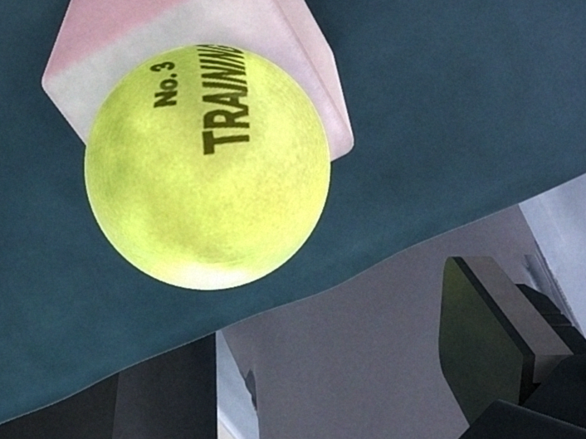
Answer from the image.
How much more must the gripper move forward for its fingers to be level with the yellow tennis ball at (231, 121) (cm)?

5.9 centimeters in the pointing direction.

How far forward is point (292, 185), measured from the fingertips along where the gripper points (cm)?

Roughly 5.9 centimeters ahead of the tips.

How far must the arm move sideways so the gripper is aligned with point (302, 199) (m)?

It's 0.026 meters to the right.

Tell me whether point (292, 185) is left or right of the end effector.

I'm going with right.

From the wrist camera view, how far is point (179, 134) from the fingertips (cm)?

About 5.9 centimeters from point (179, 134).

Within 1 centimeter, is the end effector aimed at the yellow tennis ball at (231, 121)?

no

